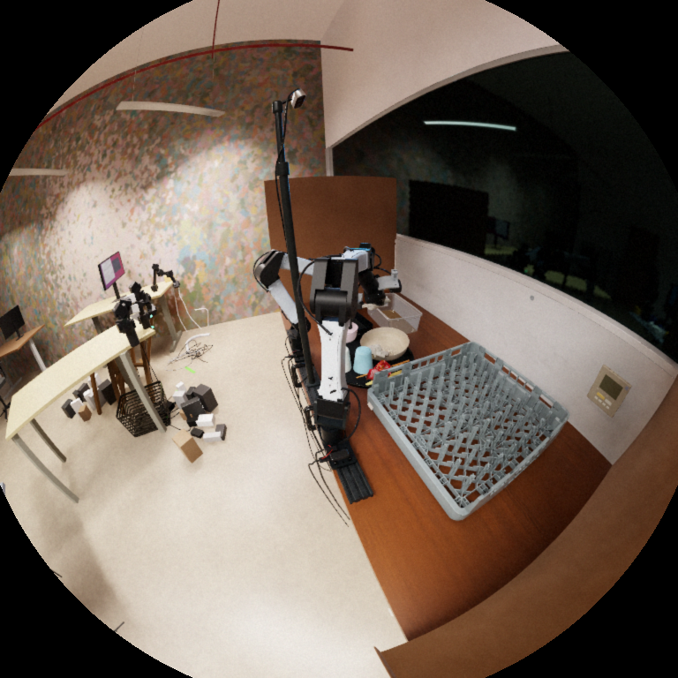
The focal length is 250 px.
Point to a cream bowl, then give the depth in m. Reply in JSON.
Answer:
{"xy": [398, 340], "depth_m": 1.091}

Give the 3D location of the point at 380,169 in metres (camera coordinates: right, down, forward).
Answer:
(0.305, -1.256, 1.585)

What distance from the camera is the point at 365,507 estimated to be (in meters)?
0.505

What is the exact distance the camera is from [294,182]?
1211 mm

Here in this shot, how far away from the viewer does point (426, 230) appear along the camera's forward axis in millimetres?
1312

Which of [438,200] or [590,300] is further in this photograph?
[438,200]

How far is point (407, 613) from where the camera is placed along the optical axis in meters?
0.270

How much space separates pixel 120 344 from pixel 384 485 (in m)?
1.762

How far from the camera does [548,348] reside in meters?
0.688

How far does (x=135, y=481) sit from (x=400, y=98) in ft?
9.882

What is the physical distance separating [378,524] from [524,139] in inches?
51.09

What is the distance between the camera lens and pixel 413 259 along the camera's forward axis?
1.434 meters

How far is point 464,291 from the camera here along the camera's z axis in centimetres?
108.1

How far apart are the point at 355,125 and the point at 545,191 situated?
1.827 m

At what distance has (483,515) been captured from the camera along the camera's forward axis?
17.17 inches

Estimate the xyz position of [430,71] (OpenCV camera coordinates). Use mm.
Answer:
(479, -1405, 732)

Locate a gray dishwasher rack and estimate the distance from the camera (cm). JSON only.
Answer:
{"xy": [477, 354], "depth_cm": 91.1}

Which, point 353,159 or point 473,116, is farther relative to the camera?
point 353,159
